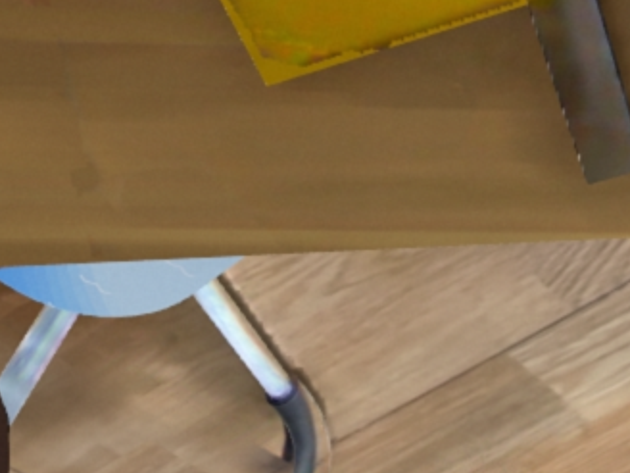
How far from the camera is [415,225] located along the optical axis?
3.51 inches

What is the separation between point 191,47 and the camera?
0.079 meters

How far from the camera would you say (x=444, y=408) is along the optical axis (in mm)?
807

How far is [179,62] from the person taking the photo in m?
0.080

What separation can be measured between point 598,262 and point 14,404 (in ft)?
1.143

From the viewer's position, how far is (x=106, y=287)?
0.308 metres

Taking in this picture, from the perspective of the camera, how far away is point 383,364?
2.549ft

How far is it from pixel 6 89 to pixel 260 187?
2.0 centimetres

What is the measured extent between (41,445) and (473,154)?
2.701 feet

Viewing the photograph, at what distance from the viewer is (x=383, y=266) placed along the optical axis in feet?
2.332

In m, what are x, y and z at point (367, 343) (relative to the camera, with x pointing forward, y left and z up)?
(0.763, -0.036, -0.071)

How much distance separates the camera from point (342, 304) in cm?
73.8

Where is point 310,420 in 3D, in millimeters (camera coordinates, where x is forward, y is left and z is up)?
(786, 2, -125)

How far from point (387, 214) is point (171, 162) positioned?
1.7 cm

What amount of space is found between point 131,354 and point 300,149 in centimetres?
71.7

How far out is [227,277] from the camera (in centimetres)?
72.7

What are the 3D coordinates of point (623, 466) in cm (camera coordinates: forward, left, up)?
(84.3, -23.1, -17.2)
